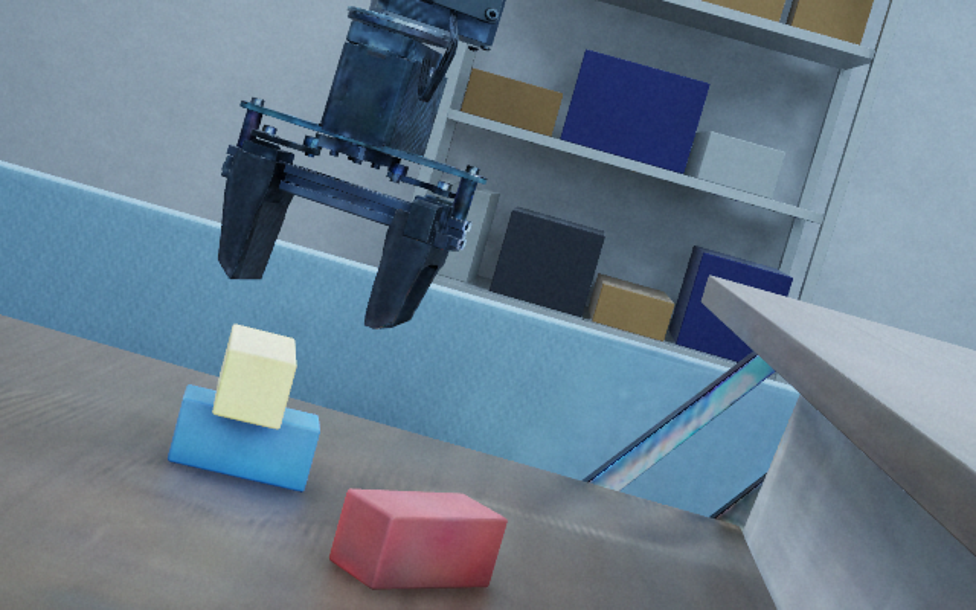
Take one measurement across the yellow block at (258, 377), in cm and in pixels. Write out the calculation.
True size ≈ 3.0 cm
Edge pixels: (221, 368), (290, 385)
Size in pixels = √((290 - 221)² + (385 - 368)²) = 71 px
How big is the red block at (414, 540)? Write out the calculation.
True size ≈ 6.7 cm
Edge pixels: (334, 538), (499, 544)
Size in pixels = √((499 - 334)² + (544 - 538)²) = 165 px
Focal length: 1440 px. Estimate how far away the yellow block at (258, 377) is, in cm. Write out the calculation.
Depth = focal length × true size / size in pixels = 1440 × 3.0 / 71 = 60.8 cm
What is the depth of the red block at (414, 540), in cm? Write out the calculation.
Depth = focal length × true size / size in pixels = 1440 × 6.7 / 165 = 58.5 cm
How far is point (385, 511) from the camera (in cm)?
53.3
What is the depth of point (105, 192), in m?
1.02
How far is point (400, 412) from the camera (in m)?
1.02
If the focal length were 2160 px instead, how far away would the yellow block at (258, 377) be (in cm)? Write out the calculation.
Depth = focal length × true size / size in pixels = 2160 × 3.0 / 71 = 91.3 cm
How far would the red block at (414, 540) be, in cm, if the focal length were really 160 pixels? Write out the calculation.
Depth = focal length × true size / size in pixels = 160 × 6.7 / 165 = 6.5 cm
